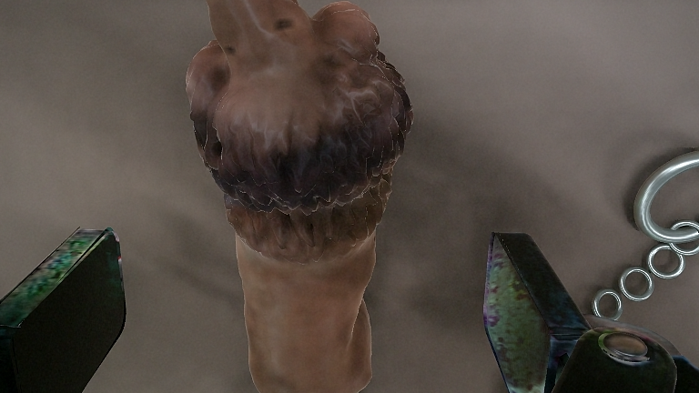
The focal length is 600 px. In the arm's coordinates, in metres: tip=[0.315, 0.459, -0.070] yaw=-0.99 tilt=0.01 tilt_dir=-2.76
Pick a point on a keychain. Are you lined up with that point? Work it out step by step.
Keychain: pixel (653, 185)
Going straight down, the gripper lands at: (316, 244)
Error right in the image ≈ 0.083 m
Error up in the image ≈ 0.009 m
Image right, in the arm's axes = (cos(yaw), sin(yaw)) = (cos(-0.99), sin(-0.99)) = (0.549, -0.836)
Image up, in the arm's axes = (-sin(yaw), cos(yaw)) = (0.836, 0.549)
Move = error right × image right + error up × image up = 0.083 × (0.549, -0.836) + 0.009 × (0.836, 0.549) = (0.053, -0.064) m
Goal = tip + move = (0.315, 0.459) + (0.053, -0.064) = (0.368, 0.395) m
Distance to move = √(0.053² + (-0.064)²) = 0.083 m
Lined up (within 0.02 m)? 0.083 ≥ 0.02, so no
